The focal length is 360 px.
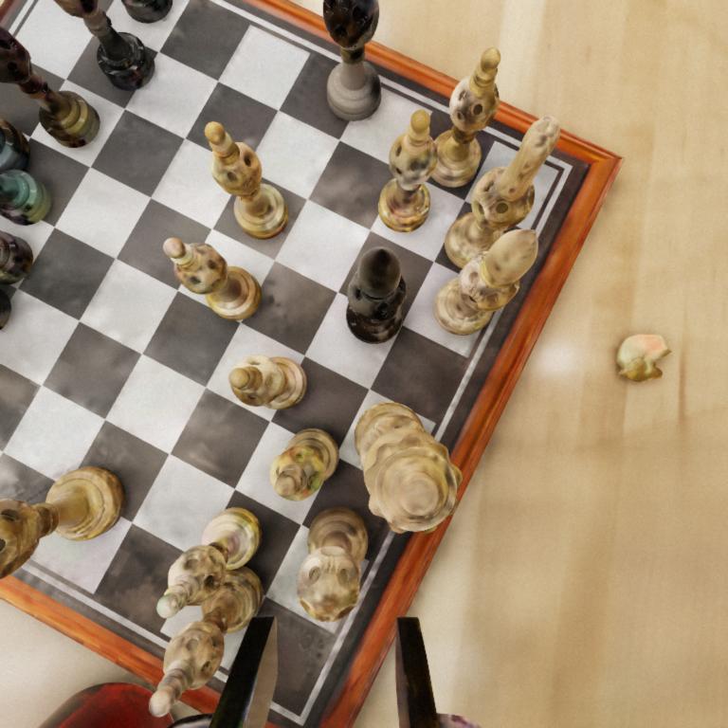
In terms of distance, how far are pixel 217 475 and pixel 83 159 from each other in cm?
19.4

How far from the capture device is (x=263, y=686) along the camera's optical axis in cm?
9.6

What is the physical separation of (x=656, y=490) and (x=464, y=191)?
204mm

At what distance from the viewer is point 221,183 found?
0.16m

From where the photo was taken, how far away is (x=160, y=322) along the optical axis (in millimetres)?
199

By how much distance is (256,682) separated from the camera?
3.51 inches

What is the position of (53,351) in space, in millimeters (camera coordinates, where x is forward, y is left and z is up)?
(197, 169, 7)

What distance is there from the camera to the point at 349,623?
185 millimetres

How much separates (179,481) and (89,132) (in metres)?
0.20

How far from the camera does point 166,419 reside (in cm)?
19.4

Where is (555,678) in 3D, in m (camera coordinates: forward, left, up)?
(0.201, -0.106, -0.174)

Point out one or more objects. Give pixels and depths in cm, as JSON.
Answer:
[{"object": "bishop", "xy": [492, 292], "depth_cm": 14.5}, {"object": "tan pawn", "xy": [247, 374], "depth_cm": 13.1}, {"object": "tall queen", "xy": [405, 499], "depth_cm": 8.6}]

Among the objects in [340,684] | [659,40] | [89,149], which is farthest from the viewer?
[659,40]

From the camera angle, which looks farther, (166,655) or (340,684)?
(340,684)

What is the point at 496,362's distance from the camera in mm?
196

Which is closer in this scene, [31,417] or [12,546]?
[12,546]

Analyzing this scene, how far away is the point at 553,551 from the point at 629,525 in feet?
0.15

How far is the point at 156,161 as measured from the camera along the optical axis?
20.6cm
